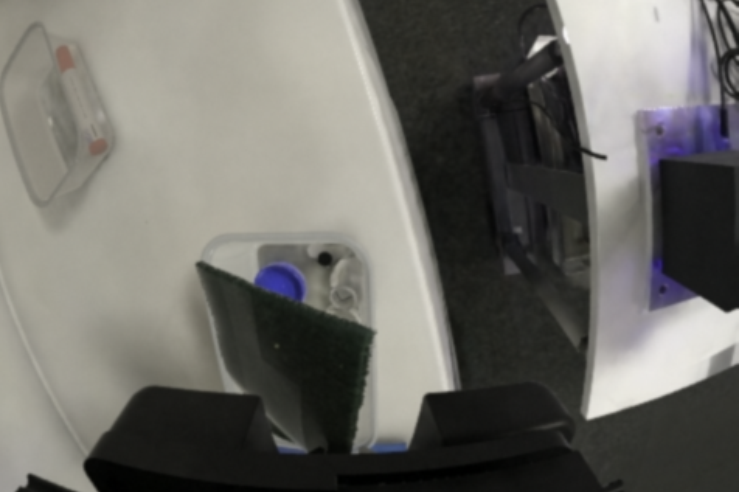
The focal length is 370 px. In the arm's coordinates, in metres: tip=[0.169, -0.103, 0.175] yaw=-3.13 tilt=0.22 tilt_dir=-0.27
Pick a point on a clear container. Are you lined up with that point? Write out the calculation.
Clear container: pixel (47, 79)
Spot straight below the gripper: (369, 350)
Gap right in the picture: about -0.359 m
Gap up in the picture: about 0.231 m
Picture right, in the arm's axes = (cos(yaw), sin(yaw)) = (cos(-3.13), sin(-3.13)) = (-1.000, -0.012)
Picture up, in the arm's axes = (-sin(yaw), cos(yaw)) = (0.012, -1.000)
Move = gap right * picture right + gap up * picture up = -0.359 * (-1.000, -0.012) + 0.231 * (0.012, -1.000) = (0.362, -0.227) m
Goal = tip + move = (0.169, -0.103) + (0.362, -0.227) = (0.531, -0.330) m
Distance to move = sqrt(0.362^2 + (-0.227)^2) = 0.427 m
Lined up (within 0.02 m)? 0.427 >= 0.02, so no
